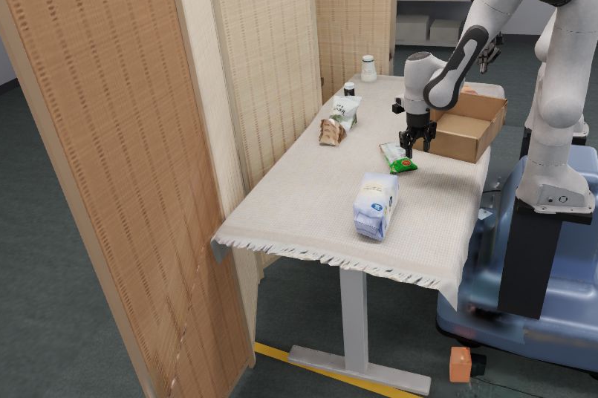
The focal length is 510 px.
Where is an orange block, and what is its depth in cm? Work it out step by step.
Location: (462, 361)
Endpoints: (460, 346), (460, 382)
Span in pixels = 382 - 346 = 36 px
True span ≈ 13.2 cm
Distance from the camera = focal length * true span / span in pixels = 510 * 13.2 / 36 = 187.0 cm
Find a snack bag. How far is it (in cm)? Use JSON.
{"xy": [395, 156], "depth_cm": 184.0}
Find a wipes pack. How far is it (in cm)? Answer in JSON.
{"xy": [373, 198], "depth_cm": 150.0}
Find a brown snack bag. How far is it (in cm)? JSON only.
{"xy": [332, 134], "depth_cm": 202.6}
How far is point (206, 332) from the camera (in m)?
1.670
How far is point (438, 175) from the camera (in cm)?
177.6
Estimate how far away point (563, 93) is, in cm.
131.8
